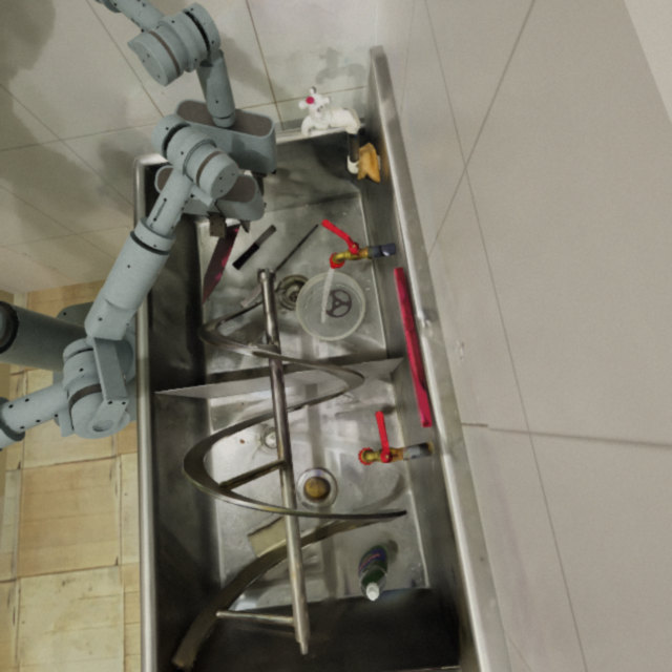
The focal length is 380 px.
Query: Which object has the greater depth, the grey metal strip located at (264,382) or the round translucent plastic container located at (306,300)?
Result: I'd go with the round translucent plastic container.
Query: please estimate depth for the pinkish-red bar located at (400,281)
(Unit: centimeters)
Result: The depth is 73.4cm.
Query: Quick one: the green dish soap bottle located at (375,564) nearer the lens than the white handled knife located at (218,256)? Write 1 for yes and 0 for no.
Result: 0
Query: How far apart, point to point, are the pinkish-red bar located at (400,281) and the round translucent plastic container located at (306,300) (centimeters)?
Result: Close to 59.3cm.
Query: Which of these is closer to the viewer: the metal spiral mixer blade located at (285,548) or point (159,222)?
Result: Point (159,222) is nearer the lens.
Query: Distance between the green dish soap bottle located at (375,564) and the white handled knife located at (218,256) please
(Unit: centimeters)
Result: roughly 83.1cm
